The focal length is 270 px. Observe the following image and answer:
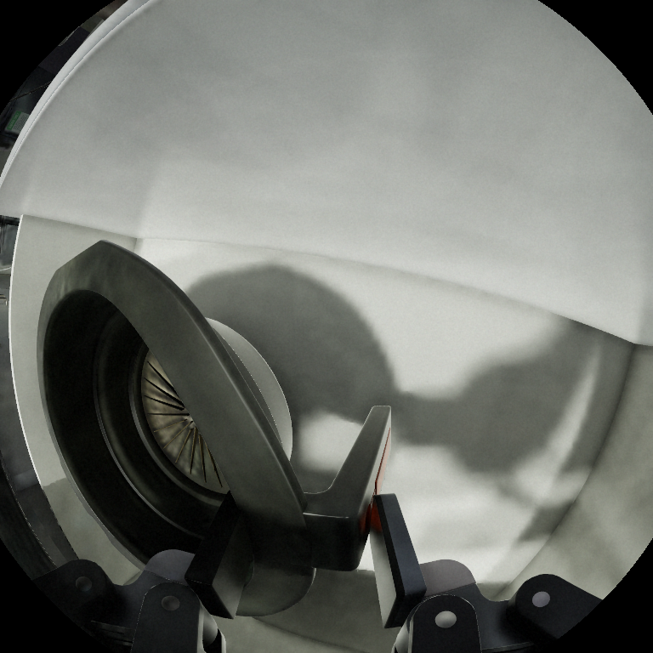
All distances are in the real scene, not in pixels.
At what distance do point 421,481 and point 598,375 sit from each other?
136 millimetres

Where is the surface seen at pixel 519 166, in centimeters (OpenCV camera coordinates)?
(2.5, -2.0, 2.3)

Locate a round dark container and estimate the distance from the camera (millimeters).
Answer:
[163, 396], 156 millimeters

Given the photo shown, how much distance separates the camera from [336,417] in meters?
0.152

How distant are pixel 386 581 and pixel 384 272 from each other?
0.135 meters

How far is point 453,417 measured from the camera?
0.134 meters

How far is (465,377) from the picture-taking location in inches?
5.20

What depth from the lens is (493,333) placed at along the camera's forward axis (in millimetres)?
127

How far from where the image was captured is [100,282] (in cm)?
6.4

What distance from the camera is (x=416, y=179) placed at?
0.038 meters

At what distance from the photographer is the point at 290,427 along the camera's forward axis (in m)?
0.130

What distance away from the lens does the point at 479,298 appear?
5.05 inches

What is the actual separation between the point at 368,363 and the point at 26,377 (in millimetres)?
251

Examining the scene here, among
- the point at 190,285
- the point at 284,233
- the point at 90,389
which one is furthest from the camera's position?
the point at 190,285

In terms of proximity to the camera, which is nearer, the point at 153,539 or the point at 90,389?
the point at 153,539

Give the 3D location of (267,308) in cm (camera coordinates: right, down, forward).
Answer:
(-3.6, -1.1, 16.0)

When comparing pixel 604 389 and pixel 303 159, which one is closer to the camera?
pixel 303 159

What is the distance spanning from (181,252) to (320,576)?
11.64 inches
